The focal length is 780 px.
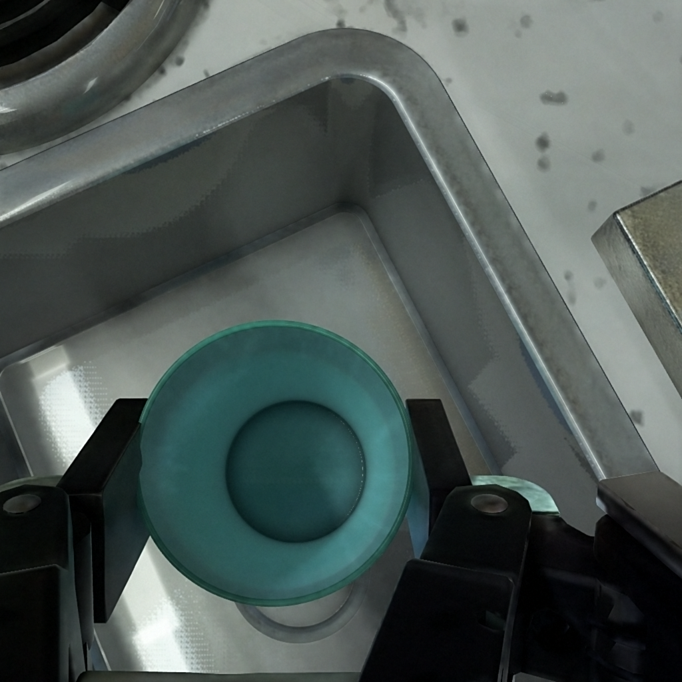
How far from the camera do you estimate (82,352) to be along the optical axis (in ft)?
0.859

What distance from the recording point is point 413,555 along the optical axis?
0.810 feet

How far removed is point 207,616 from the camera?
0.244m

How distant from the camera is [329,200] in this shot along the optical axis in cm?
26.5

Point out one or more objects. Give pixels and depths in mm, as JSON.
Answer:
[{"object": "teal cup", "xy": [246, 510], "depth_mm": 191}]

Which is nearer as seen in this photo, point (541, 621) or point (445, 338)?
point (541, 621)

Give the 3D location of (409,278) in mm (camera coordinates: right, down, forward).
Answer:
(22, -20, 254)

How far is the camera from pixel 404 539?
0.813ft

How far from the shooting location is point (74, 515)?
0.354 feet

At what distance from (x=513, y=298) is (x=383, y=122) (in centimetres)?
6.3

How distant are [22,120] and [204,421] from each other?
0.308 feet

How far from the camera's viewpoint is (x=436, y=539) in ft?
0.304

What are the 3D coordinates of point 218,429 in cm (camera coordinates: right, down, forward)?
(-2.8, 2.0, 17.8)

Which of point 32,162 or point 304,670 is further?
point 304,670

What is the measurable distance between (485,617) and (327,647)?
0.184 metres

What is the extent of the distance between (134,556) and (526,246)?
121mm

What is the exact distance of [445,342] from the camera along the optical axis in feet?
0.808

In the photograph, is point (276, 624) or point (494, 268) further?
point (276, 624)
